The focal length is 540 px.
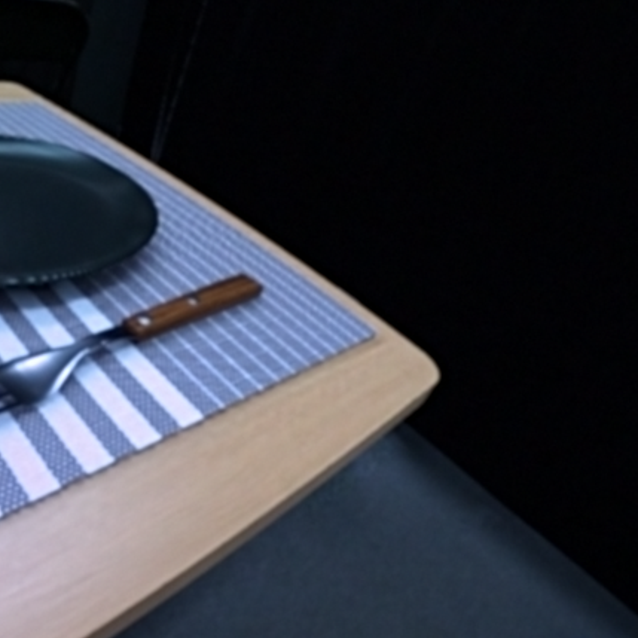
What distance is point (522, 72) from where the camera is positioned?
2.849ft

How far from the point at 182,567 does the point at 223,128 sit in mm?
1235

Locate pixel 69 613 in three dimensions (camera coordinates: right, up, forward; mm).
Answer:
(-69, -81, 123)

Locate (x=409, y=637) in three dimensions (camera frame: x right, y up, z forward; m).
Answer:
(0.184, -0.584, 0.874)

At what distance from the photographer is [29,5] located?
82.2 centimetres

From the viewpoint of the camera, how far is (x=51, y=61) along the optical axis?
3.243ft

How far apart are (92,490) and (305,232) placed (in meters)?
1.108

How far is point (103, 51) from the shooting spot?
127.8 centimetres

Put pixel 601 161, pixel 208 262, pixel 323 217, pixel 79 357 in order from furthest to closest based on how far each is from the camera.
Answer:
pixel 323 217 → pixel 601 161 → pixel 208 262 → pixel 79 357

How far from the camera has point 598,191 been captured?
85.9 cm

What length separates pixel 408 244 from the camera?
1111 millimetres

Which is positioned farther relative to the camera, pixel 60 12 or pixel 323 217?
pixel 323 217

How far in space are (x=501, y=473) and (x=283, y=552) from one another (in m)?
0.500

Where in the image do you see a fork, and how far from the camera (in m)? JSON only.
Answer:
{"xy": [51, 363], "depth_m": 0.191}

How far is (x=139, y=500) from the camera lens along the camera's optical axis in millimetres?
167

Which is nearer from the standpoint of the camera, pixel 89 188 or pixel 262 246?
pixel 89 188

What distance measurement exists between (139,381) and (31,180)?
0.194 meters

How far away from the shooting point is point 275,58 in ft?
3.724
